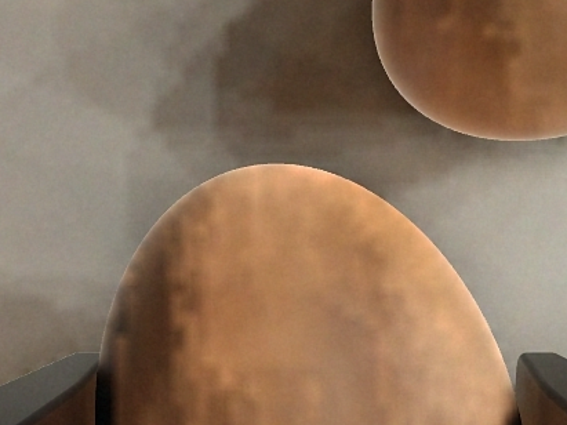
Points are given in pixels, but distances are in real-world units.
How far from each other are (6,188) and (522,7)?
87mm

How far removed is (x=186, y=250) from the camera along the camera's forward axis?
9.7cm

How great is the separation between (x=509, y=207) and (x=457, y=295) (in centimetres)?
6.1

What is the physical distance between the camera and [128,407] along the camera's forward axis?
0.312 ft

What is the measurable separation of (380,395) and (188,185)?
0.079m

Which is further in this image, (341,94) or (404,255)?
(341,94)

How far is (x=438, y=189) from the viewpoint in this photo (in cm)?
15.8

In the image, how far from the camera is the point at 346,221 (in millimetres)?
97

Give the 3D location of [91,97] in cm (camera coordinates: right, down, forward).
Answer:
(-3.0, -1.8, 16.3)

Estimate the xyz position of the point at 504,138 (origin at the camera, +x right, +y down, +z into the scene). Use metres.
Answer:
(0.029, -0.010, 0.134)

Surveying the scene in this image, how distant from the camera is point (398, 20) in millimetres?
127

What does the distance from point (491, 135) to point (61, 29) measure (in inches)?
2.79

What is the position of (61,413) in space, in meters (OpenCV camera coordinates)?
(-0.021, 0.019, 0.096)

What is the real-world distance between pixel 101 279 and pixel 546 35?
80mm

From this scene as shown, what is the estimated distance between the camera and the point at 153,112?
0.531ft

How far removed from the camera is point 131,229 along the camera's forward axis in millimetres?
162

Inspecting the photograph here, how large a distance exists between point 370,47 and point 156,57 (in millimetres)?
33

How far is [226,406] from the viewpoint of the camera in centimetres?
8.9

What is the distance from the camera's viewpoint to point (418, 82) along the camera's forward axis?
0.422 ft
